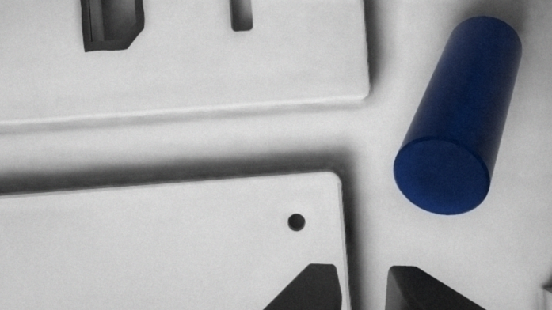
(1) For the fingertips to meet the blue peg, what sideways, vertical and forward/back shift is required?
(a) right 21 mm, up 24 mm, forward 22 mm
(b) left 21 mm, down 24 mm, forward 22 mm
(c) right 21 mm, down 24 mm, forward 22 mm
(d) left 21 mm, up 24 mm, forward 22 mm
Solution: a
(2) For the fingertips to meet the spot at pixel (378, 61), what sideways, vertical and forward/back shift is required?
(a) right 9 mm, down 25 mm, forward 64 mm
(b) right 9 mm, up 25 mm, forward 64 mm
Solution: b
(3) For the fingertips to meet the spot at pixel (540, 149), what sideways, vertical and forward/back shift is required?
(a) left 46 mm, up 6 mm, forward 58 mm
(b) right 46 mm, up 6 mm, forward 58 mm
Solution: b
